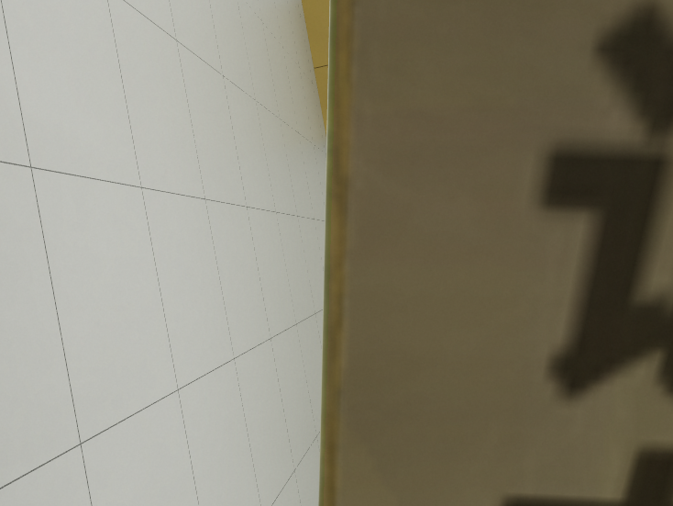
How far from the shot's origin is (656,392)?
0.034 metres

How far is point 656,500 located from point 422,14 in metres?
0.026

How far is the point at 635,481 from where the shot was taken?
0.037 metres

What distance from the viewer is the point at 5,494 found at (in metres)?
1.775

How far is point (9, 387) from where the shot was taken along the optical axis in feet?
6.120

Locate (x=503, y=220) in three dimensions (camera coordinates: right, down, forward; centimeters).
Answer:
(0.7, -0.1, 3.1)

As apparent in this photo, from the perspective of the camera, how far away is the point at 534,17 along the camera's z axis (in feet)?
0.089

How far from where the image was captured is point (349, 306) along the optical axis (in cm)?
3.3

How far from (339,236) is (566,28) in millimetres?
12

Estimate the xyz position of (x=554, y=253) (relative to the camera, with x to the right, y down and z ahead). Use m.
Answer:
(0.009, 0.000, 0.031)

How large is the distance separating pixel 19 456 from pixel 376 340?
80.40 inches

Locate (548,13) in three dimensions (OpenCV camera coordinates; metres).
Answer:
(0.008, -0.009, 0.027)

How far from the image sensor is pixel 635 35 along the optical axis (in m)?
0.027

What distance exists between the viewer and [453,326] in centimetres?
3.3

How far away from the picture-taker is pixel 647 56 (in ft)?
0.090
